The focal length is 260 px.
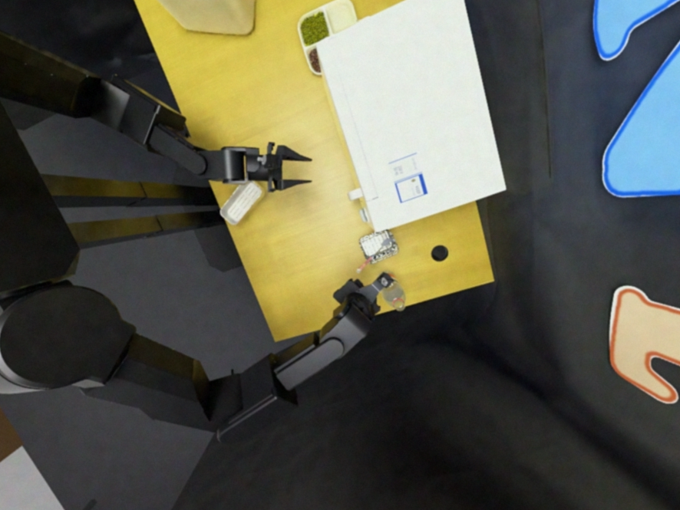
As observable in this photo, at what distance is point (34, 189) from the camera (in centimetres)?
30.6

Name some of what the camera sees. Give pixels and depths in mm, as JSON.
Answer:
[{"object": "white rectangular tray", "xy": [246, 195], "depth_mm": 852}, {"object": "white microwave oven", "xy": [428, 56], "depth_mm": 560}]

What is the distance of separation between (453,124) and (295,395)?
670 millimetres

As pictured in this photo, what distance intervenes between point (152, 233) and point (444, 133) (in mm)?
770

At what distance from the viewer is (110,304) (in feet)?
1.11

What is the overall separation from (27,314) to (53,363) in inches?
2.40

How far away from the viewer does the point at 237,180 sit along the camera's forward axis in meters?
0.56

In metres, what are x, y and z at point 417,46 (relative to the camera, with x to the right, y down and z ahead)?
(0.155, -0.426, 0.556)

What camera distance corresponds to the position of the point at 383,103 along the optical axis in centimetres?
57.8

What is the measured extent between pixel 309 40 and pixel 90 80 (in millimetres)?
566

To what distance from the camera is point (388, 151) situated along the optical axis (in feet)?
1.96

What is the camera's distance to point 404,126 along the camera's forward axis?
0.59 metres

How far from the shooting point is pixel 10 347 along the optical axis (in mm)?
245

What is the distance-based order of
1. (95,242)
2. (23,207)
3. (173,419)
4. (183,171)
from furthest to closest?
(183,171)
(95,242)
(173,419)
(23,207)

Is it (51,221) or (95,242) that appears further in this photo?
(95,242)

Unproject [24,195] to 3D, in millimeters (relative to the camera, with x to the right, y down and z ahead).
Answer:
(-389, -73, 294)

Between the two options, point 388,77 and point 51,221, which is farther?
point 388,77

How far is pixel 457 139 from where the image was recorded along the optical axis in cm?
59.1
